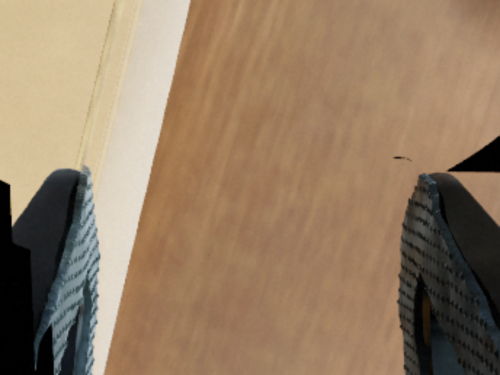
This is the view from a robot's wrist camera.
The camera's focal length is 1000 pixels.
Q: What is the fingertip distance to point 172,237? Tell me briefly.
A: Distance from the claw tips to point 172,237 is estimated at 14.0 cm.
